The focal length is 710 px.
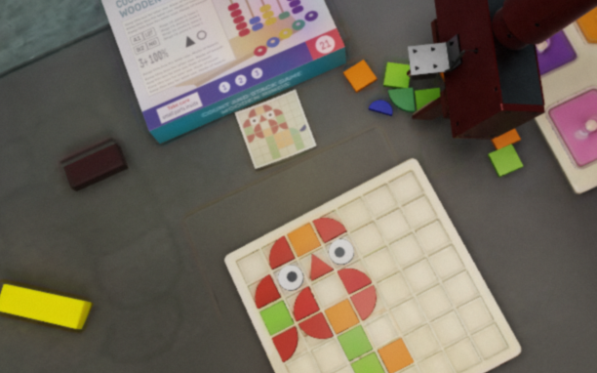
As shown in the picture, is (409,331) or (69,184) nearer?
(409,331)

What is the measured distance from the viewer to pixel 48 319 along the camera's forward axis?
2.349 ft

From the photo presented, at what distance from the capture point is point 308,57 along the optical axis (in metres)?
0.729

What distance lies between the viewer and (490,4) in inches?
22.76

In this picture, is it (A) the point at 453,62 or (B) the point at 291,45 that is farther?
(B) the point at 291,45

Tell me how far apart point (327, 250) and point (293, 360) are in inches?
4.49

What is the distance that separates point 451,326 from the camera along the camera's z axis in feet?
2.238

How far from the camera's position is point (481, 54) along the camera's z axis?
58.3 cm

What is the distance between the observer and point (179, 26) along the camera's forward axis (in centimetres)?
75.2

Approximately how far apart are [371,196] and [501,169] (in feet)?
0.437

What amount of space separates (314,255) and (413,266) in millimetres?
98

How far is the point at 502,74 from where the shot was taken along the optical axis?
565mm

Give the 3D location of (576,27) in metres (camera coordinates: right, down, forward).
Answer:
(0.286, -0.163, 0.732)

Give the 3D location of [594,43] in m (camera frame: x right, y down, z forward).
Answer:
(0.302, -0.146, 0.725)

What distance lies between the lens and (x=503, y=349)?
2.205 ft

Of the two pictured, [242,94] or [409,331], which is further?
[242,94]

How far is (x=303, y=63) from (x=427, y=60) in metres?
0.149
